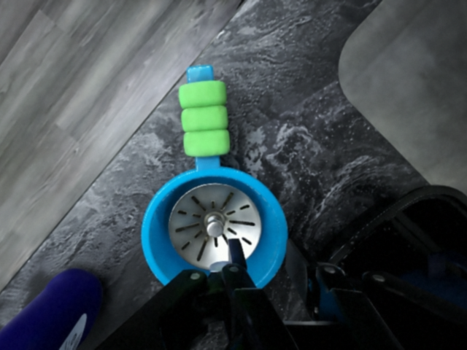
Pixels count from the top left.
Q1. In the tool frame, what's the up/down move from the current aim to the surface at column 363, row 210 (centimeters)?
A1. 0.6 centimeters up

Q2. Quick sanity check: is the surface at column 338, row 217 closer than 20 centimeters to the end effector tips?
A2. yes

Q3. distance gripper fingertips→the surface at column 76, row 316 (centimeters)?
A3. 16.3 centimeters

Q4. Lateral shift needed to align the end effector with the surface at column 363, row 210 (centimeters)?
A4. 11.4 centimeters to the right

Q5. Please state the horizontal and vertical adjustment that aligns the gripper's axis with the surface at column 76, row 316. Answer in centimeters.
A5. 14.4 centimeters to the left, 7.1 centimeters down

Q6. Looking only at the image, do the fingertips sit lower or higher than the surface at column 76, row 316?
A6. higher

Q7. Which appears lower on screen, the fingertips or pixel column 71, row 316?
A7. pixel column 71, row 316

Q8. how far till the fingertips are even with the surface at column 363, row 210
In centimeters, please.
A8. 8.3 centimeters

